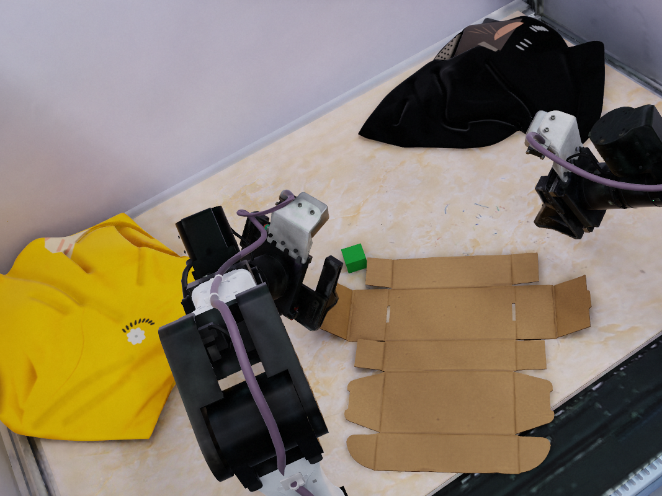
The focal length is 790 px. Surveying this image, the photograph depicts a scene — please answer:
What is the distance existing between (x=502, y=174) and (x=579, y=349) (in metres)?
0.346

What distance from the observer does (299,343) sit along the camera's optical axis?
1.122 m

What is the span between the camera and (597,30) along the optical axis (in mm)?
1472

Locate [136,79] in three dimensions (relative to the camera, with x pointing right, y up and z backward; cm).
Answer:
(-30.7, 26.6, -124.8)

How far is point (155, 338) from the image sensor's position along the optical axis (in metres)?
1.124

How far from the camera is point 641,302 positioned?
3.448 feet

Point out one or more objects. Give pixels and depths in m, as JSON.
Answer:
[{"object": "unfolded brown cardboard box", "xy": [456, 394], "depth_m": 1.016}, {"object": "small green cube", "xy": [355, 262], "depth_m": 1.170}, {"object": "yellow shirt", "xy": [121, 284], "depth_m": 1.158}, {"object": "black shirt", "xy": [490, 105], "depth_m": 1.293}]

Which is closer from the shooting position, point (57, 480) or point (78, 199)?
point (57, 480)

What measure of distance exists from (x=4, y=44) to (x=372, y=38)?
2.084ft

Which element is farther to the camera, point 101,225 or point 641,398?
point 101,225

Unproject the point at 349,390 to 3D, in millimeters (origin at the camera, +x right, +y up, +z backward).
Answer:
(25, -190, -1048)

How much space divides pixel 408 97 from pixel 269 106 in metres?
0.249

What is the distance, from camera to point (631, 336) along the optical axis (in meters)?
1.022

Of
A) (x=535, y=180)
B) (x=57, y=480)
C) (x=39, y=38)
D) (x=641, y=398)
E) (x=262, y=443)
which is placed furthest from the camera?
(x=535, y=180)

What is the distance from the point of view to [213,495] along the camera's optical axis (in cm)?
99.8

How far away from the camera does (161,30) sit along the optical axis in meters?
1.220

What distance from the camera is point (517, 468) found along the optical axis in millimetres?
937

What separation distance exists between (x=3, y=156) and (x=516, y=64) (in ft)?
2.726
